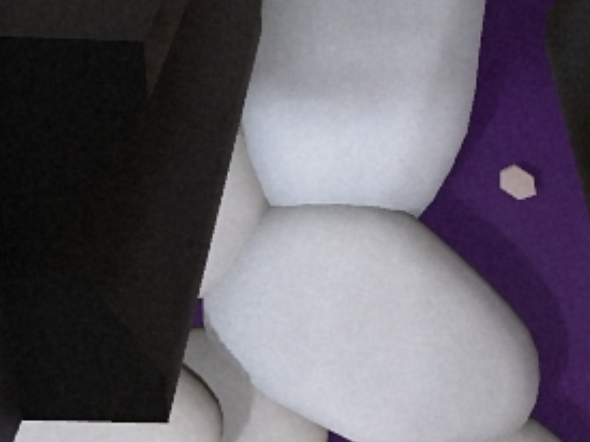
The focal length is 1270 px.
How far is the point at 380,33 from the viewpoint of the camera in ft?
0.385

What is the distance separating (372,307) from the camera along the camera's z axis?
0.127m

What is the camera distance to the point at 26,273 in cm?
6.4

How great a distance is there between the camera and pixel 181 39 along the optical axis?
9.0cm

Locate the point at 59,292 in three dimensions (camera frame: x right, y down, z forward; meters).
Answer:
(-0.011, 0.003, 0.064)

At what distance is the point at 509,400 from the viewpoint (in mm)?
130

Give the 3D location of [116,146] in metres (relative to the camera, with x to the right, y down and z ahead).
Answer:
(-0.008, -0.003, 0.060)

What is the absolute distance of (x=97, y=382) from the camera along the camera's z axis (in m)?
0.067

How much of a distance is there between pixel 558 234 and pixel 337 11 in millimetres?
37

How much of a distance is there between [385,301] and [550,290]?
22 mm

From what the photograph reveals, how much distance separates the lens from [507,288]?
13.8 centimetres

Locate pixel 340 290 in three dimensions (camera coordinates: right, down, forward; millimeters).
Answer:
(4, 7, 127)

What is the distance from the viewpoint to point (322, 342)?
12.8 cm

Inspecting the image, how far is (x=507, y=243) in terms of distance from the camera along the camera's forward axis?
0.136 metres
